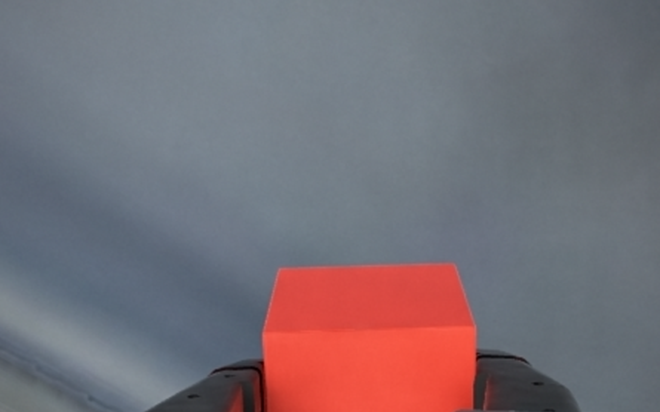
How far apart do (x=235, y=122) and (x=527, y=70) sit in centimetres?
7.0

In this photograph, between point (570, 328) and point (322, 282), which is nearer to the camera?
point (322, 282)

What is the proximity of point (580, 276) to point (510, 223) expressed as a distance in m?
0.02

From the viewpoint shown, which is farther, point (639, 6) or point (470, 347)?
point (639, 6)

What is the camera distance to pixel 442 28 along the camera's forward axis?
21.5 centimetres

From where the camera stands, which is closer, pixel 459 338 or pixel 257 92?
pixel 459 338

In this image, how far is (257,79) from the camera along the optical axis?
0.22 metres

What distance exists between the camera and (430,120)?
0.22m

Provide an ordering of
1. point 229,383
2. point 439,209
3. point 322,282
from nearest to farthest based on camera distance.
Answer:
point 229,383, point 322,282, point 439,209

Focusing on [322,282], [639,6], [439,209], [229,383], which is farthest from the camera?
[439,209]

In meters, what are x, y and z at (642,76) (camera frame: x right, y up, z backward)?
(0.072, 0.030, -0.217)

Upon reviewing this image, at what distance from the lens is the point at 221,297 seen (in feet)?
0.81

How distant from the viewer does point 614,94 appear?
219mm

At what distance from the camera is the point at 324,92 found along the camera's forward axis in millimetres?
222

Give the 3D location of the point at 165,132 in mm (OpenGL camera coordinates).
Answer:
(-39, 18, -229)

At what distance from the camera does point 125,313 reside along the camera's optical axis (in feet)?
0.81

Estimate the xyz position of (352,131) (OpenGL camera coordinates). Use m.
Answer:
(0.005, 0.018, -0.226)

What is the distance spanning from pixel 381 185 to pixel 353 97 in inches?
0.93

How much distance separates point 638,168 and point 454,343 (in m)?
0.11

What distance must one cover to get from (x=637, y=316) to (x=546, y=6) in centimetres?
8.5

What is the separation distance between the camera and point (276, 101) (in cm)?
22.4

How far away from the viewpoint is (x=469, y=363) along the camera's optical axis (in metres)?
0.13
